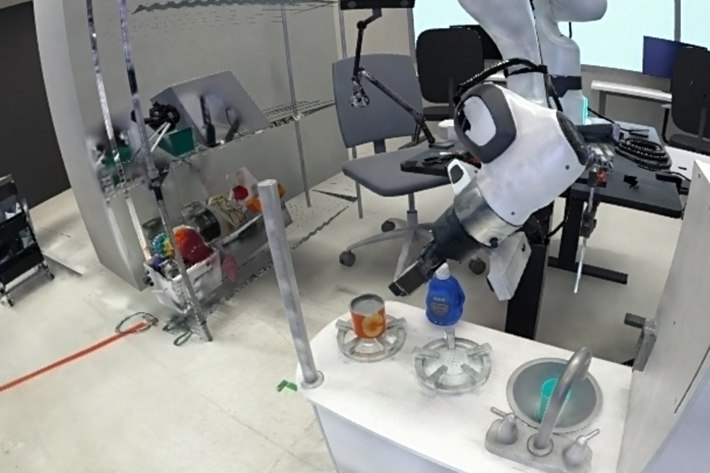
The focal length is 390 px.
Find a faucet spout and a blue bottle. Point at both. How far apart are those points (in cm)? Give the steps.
Faucet spout: at (580, 364), depth ≈ 41.7 cm
Blue bottle: at (450, 298), depth ≈ 71.3 cm
Difference across the image ≈ 12.7 cm
Depth difference = 71.3 - 41.7 = 29.6 cm
Distance = sqrt(difference across the image^2 + depth difference^2) = sqrt(12.7^2 + 29.6^2) = 32.2 cm
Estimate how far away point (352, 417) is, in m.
0.576
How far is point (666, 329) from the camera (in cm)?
41.8
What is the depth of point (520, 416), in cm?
54.4
